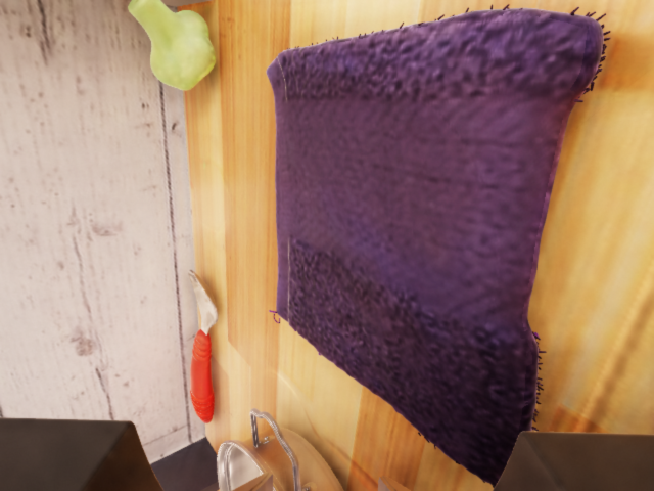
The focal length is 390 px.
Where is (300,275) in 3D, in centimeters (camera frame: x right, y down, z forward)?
(-1.0, 1.1, 14.5)

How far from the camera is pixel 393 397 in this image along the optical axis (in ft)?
0.375

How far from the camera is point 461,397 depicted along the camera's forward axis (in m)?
0.093

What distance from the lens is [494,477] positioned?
9.0cm

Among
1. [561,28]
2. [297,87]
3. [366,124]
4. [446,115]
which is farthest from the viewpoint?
[297,87]

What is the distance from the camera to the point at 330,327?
0.135m

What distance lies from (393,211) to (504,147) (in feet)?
0.107

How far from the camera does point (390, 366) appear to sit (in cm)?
11.2

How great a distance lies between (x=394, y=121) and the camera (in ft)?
0.312

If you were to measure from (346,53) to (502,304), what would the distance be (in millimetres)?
73

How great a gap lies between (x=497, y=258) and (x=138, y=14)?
17.4 centimetres

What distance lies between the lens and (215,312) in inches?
10.01

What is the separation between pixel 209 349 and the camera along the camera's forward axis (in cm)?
27.1

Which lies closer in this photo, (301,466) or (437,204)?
(437,204)

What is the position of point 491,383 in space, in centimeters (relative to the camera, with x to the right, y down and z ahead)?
(3.6, 3.0, 8.6)

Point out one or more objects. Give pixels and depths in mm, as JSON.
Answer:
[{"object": "utensil", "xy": [199, 355], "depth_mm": 270}, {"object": "green toy vegetable", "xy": [182, 44], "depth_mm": 175}]

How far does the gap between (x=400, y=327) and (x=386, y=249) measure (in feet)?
0.071

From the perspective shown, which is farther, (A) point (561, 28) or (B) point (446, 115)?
(B) point (446, 115)
